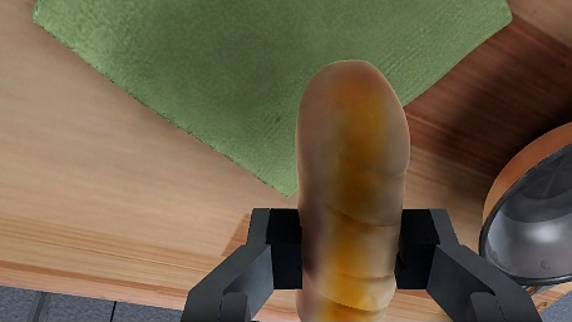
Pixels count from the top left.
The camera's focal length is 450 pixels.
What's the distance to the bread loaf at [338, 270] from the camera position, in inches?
5 in, roughly.
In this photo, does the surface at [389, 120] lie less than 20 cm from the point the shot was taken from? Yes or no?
Yes.
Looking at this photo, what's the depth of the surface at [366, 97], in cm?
I'd estimate 10 cm.
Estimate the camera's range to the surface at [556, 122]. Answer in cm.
Estimated at 19 cm.
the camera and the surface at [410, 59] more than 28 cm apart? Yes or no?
No.
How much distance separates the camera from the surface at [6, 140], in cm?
The camera is 17 cm from the surface at [6, 140].
